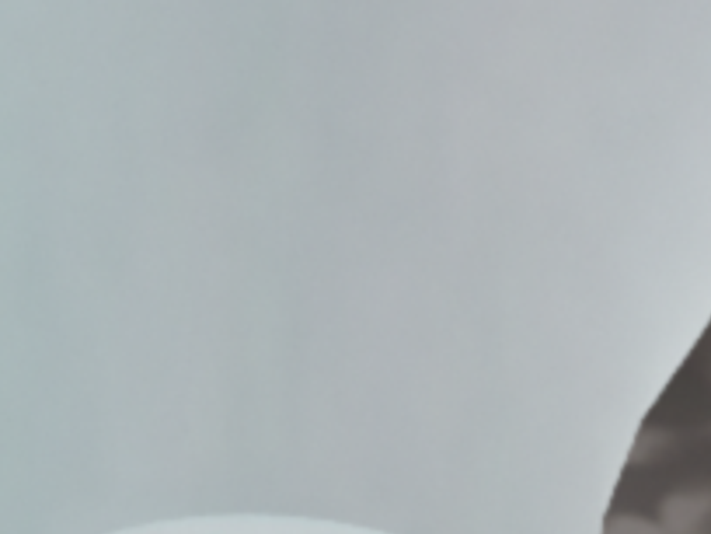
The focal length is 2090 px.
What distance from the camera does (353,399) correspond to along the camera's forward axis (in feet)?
0.298

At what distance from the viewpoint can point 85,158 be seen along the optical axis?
0.099m

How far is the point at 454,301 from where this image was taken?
9.6cm

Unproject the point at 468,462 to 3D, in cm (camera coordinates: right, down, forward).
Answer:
(0.5, 0.9, 9.2)

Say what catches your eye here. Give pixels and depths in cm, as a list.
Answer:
- white plastic bulb housing (426, 284): 9.6 cm

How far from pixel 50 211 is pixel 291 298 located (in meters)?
0.014

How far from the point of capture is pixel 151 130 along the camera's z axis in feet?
0.323

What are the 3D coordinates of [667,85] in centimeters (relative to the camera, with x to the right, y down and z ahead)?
(1.6, -0.9, 10.8)

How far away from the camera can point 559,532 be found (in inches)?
3.74

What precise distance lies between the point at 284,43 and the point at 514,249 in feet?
0.048

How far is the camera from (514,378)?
9.6 centimetres

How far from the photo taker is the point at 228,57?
0.326 ft

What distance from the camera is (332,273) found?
0.095m
